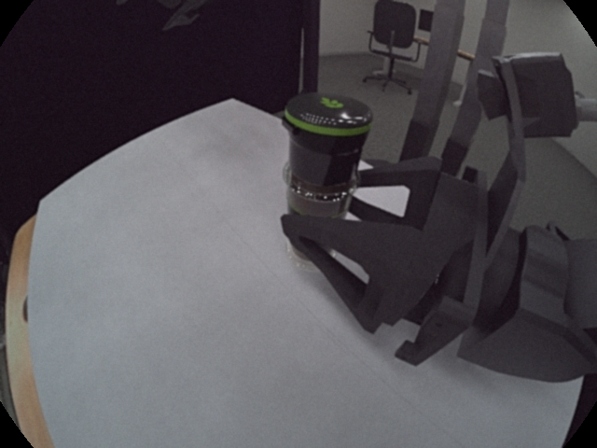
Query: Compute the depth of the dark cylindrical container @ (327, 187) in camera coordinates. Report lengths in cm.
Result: The depth is 11 centimetres.
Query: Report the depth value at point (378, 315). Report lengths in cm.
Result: It's roughly 10 centimetres from the lens.
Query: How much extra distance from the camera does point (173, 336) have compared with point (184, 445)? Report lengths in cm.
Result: Around 6 centimetres deeper.
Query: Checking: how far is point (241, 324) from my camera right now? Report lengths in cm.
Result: Roughly 17 centimetres.
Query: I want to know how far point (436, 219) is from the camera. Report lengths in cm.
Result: It's about 9 centimetres away.
